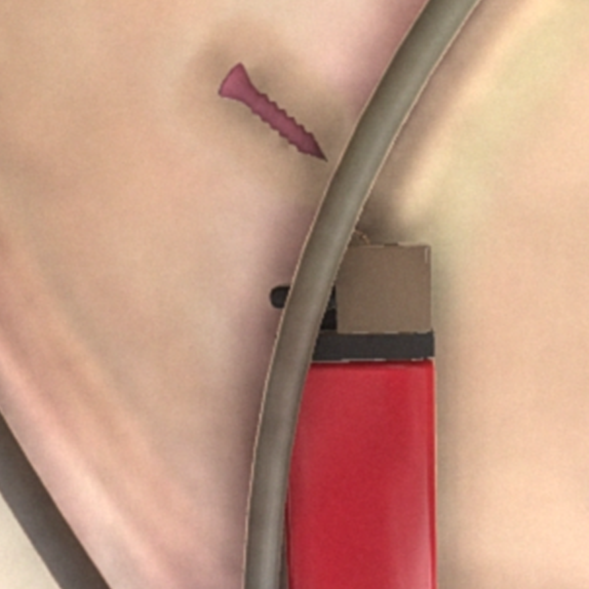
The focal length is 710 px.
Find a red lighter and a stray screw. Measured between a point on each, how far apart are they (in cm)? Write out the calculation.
Red lighter: at (381, 517), depth ≈ 10.7 cm
Stray screw: at (279, 119), depth ≈ 10.4 cm
Offset across the image ≈ 6.1 cm
Depth offset = 10.7 - 10.4 = 0.3 cm
Total distance = √(offset across the image² + depth offset²) = √(6.1² + 0.3²) = 6.1 cm
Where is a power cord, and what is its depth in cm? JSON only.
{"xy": [69, 562], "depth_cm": 10.1}
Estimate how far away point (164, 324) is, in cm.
11.5
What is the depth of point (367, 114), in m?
0.094
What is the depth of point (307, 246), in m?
0.098
